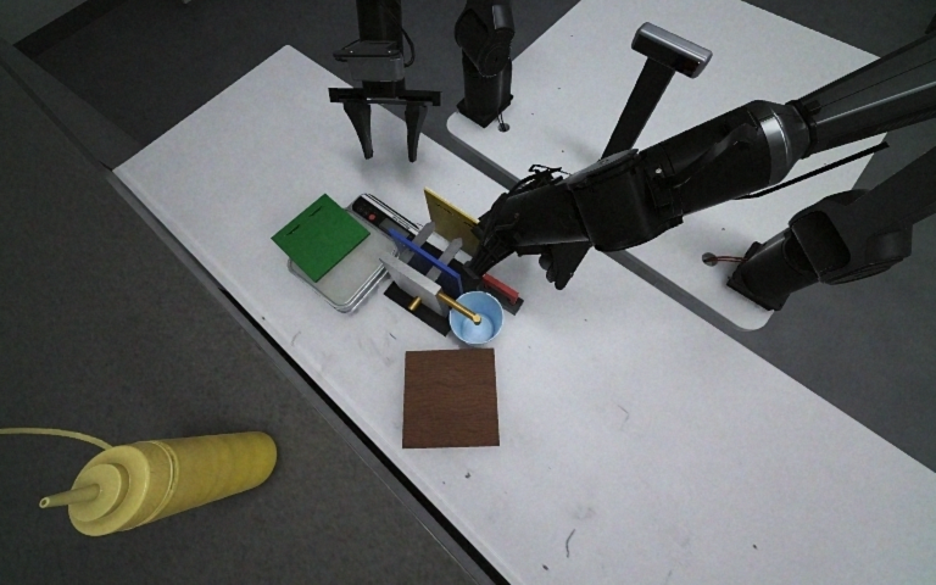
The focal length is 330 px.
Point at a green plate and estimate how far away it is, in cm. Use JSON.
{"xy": [317, 248], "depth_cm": 54.5}
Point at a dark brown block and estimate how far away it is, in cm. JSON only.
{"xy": [445, 386], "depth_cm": 46.1}
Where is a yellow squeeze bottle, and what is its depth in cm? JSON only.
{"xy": [194, 462], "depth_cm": 28.2}
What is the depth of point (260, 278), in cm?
58.1
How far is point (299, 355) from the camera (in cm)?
53.0
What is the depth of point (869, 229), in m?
0.35
